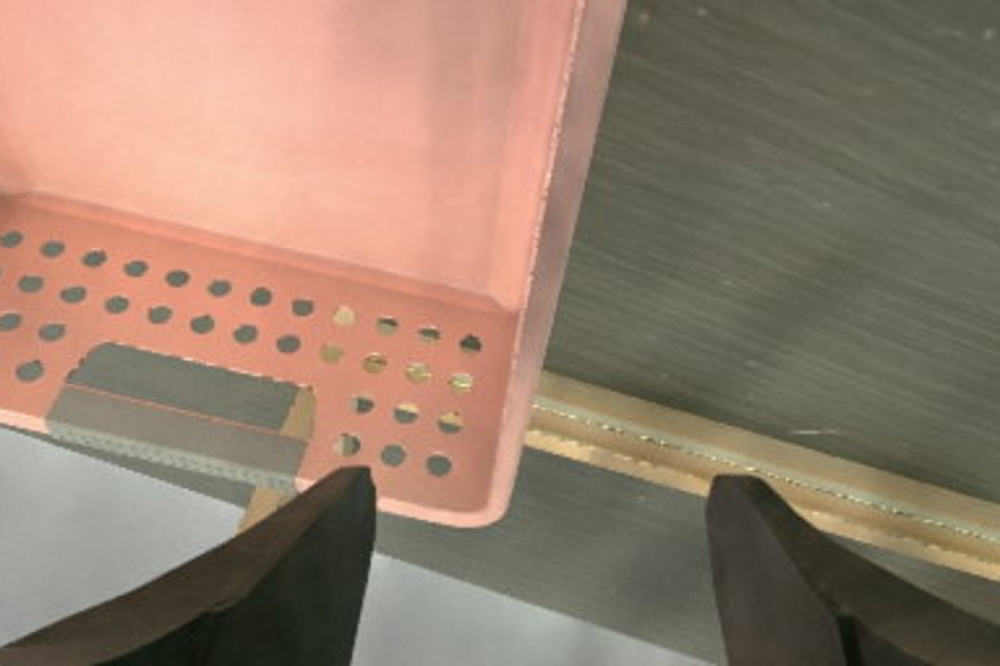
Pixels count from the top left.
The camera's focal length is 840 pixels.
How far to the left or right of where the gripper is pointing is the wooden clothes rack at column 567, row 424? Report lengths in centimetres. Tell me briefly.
Just about 1.4 cm to the right.
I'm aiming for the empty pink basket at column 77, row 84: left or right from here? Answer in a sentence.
I'd say left.
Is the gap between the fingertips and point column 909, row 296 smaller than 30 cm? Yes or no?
yes
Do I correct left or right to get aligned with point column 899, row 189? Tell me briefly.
Hmm, right.
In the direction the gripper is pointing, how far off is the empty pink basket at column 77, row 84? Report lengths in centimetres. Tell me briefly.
15.0 cm ahead.
